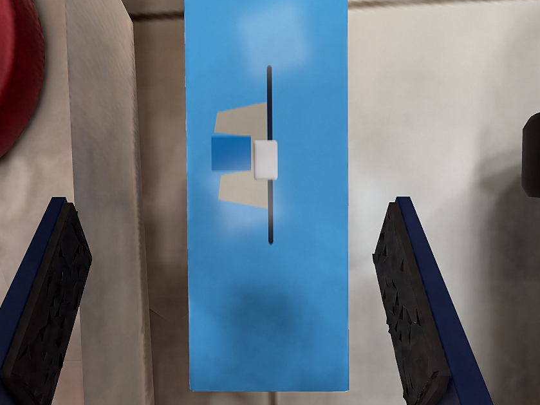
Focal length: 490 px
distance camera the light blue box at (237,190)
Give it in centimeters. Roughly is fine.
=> About 17 cm.
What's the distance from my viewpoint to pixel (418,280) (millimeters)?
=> About 118 mm.
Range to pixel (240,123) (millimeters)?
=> About 169 mm.
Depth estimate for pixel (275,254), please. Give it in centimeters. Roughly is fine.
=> About 17 cm.
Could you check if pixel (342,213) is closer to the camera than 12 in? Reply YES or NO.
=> YES.
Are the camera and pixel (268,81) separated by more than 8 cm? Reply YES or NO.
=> YES.
